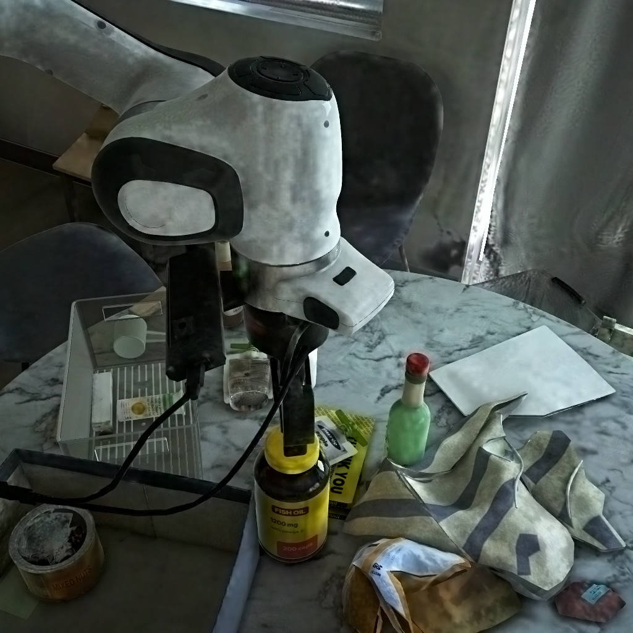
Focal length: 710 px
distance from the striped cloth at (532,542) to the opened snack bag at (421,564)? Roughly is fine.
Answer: 5 inches
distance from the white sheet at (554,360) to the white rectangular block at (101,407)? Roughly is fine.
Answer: 25 inches
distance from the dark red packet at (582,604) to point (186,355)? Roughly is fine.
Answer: 20 inches
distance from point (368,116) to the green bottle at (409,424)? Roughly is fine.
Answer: 53 inches
